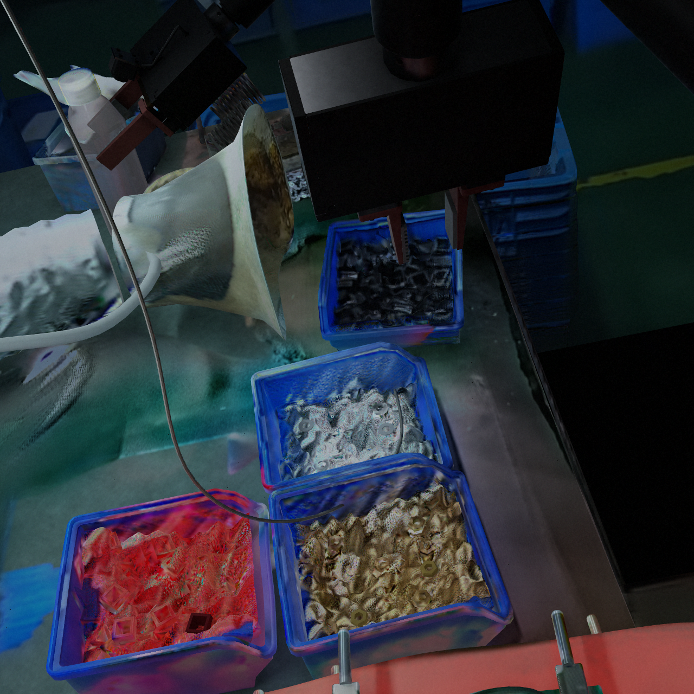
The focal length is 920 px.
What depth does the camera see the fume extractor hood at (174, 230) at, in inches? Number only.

29.9

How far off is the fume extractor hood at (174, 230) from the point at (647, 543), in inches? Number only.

26.7

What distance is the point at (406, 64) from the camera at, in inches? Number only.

17.7

